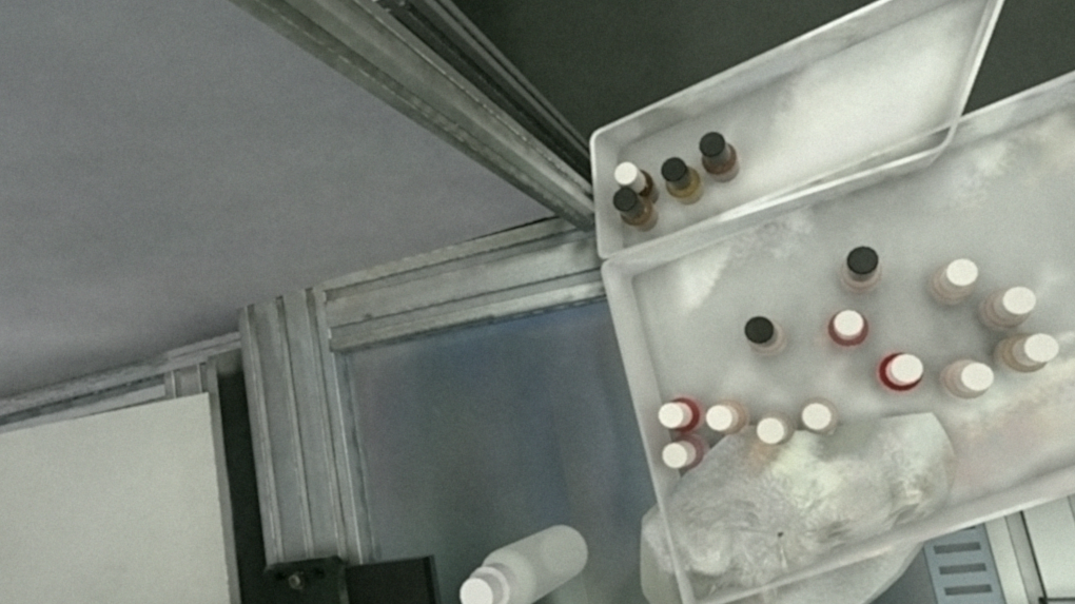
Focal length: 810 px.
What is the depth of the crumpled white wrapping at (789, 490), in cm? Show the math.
Actual size ≈ 15.7 cm
Edges: (674, 538), (941, 427)
Size in pixels = sqrt((941 - 674)^2 + (538 - 427)^2) = 289 px
Depth = focal length * actual size / size in pixels = 810 * 15.7 / 289 = 44.0 cm
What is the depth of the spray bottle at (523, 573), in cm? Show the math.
Actual size ≈ 3.2 cm
Edges: (509, 545), (537, 599)
Size in pixels = sqrt((537 - 509)^2 + (599 - 545)^2) = 61 px
Depth = focal length * actual size / size in pixels = 810 * 3.2 / 61 = 42.5 cm
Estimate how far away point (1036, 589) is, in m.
0.43
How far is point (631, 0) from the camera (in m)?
1.52
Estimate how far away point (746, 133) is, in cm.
50.7
